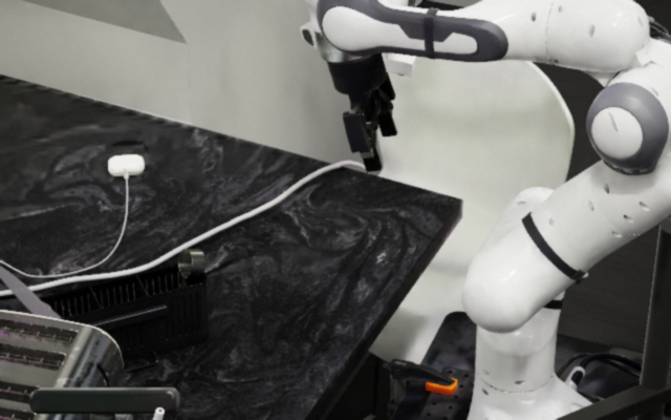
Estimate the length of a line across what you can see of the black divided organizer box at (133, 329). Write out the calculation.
True span ≈ 13.9 cm
Edge pixels: (120, 277), (143, 369)
Span in pixels = sqrt((143 - 120)^2 + (369 - 277)^2) = 95 px
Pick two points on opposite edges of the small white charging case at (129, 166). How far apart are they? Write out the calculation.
True span ≈ 5.9 cm
Edge pixels: (108, 166), (144, 166)
Span in pixels = 144 - 108 = 36 px
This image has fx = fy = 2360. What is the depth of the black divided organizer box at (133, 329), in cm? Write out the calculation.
Distance = focal length * true span / span in pixels = 2360 * 13.9 / 95 = 345.3 cm
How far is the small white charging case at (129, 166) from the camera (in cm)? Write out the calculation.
Distance = focal length * true span / span in pixels = 2360 * 5.9 / 36 = 386.8 cm
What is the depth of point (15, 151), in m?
3.906
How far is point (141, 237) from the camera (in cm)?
372.0
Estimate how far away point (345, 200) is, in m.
3.797
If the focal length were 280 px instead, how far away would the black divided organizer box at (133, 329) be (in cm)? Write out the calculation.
Distance = focal length * true span / span in pixels = 280 * 13.9 / 95 = 41.0 cm
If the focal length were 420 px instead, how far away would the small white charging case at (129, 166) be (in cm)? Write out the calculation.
Distance = focal length * true span / span in pixels = 420 * 5.9 / 36 = 68.8 cm
